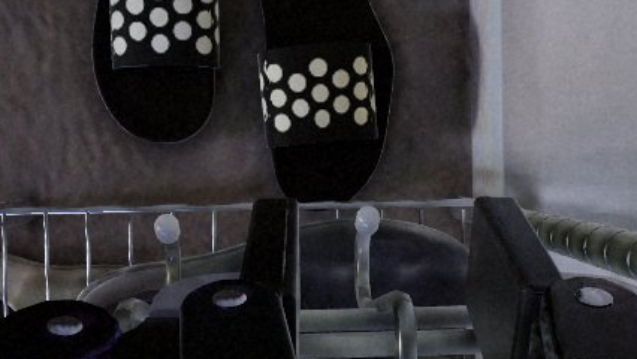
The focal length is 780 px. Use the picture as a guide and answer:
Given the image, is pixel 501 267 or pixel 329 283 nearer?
pixel 501 267

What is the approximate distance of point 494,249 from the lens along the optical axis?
119mm

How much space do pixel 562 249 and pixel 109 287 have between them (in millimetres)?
284

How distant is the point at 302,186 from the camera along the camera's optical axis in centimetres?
69.4

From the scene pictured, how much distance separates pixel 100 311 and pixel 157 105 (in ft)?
2.01

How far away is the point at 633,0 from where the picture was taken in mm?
418

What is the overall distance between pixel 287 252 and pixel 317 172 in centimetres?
58.2

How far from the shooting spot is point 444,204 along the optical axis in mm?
574

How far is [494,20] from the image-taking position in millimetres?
661

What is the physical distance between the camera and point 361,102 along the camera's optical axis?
67.0 centimetres

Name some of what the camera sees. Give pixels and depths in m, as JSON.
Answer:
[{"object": "slide sandal", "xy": [150, 53], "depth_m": 0.655}]

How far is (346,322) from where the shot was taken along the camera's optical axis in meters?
0.16

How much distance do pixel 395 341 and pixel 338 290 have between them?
1.230ft

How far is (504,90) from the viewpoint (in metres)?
0.65

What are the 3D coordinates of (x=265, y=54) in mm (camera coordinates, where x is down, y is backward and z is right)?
(-105, -667, -45)

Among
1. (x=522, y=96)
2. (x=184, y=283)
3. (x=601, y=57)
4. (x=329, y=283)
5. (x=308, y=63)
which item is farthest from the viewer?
(x=308, y=63)

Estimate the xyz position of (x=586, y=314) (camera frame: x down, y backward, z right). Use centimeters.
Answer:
(1.5, -8.9, 3.1)

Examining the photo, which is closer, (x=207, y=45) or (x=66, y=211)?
(x=66, y=211)
